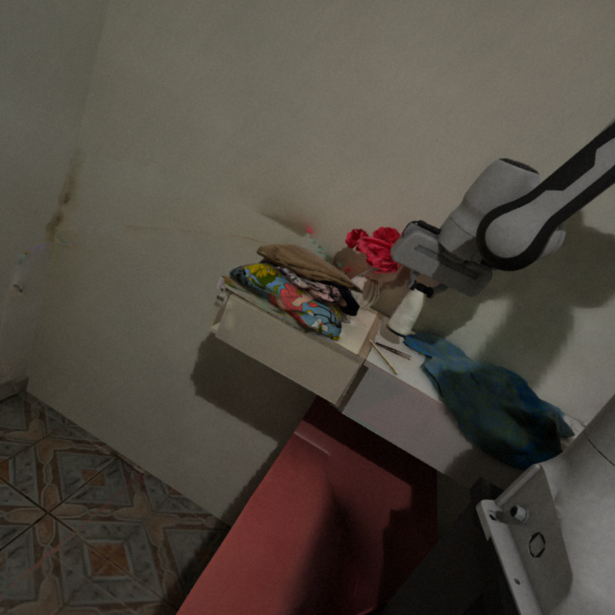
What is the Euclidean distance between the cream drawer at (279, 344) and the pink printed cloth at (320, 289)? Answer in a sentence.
The direct distance between the cream drawer at (279, 344) and the pink printed cloth at (320, 289) works out to 133 millimeters.

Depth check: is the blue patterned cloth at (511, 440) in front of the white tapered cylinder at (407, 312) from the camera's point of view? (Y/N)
Y

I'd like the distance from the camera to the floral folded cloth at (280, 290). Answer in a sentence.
The floral folded cloth at (280, 290) sits 767 millimeters from the camera.

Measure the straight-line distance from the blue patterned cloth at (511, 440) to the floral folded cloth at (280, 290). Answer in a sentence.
The distance separating the blue patterned cloth at (511, 440) and the floral folded cloth at (280, 290) is roughly 489 millimeters.

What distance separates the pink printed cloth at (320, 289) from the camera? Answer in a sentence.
The camera is separated from the pink printed cloth at (320, 289) by 785 millimeters.

